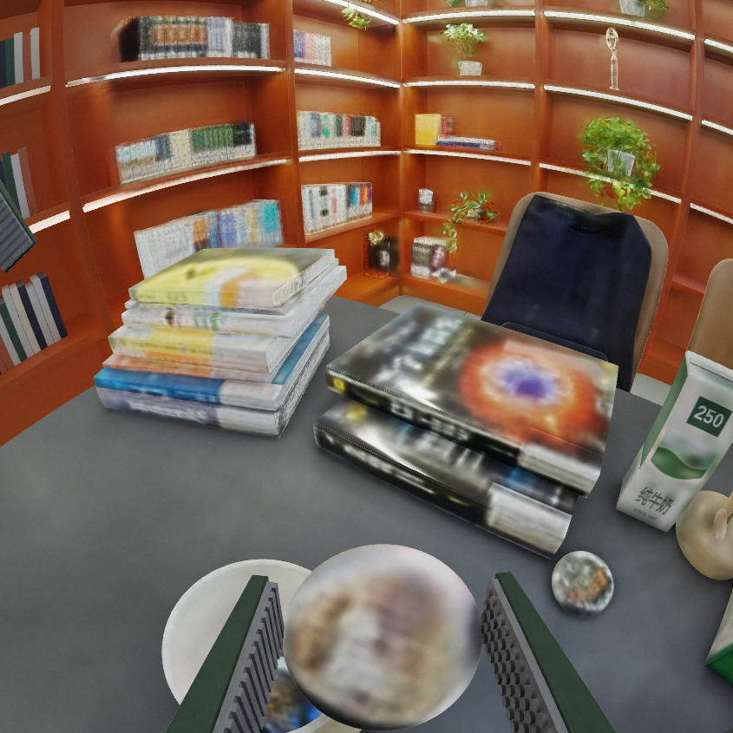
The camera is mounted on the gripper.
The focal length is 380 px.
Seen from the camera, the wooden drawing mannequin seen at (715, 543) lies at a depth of 0.181 metres.
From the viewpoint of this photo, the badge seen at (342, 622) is 0.093 metres away.
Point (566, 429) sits 0.257 metres from the camera.
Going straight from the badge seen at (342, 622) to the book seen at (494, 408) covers 0.219 metres.
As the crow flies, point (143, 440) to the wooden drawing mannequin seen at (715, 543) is 0.511 metres.
